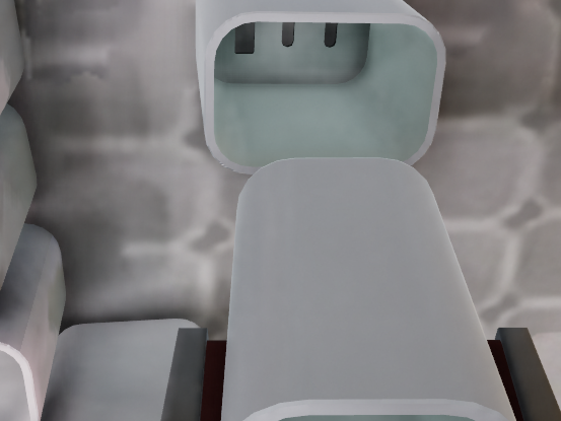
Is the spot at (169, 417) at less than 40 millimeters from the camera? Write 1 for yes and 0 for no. 0
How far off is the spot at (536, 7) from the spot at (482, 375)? 138 millimeters.
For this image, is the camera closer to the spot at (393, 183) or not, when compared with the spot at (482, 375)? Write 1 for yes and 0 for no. 0
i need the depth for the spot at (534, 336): 237 millimeters.
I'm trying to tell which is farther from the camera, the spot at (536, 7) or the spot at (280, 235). The spot at (536, 7).
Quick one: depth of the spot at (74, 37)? 178 millimeters.
